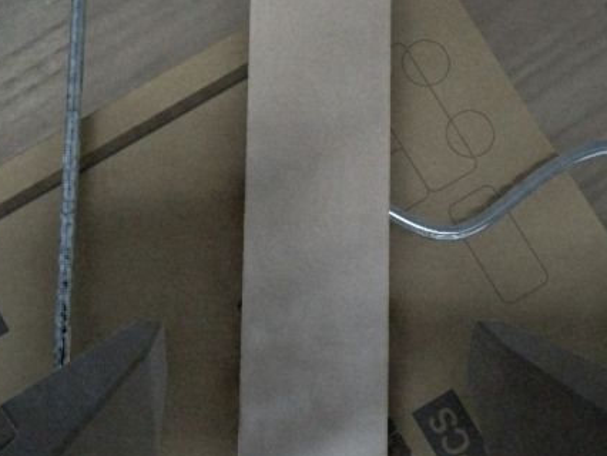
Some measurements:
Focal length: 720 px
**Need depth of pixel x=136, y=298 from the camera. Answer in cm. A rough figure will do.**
Approximately 15 cm.

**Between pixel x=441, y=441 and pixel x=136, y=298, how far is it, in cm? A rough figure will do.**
7 cm or so.

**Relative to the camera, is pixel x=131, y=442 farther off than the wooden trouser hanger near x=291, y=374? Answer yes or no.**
No.

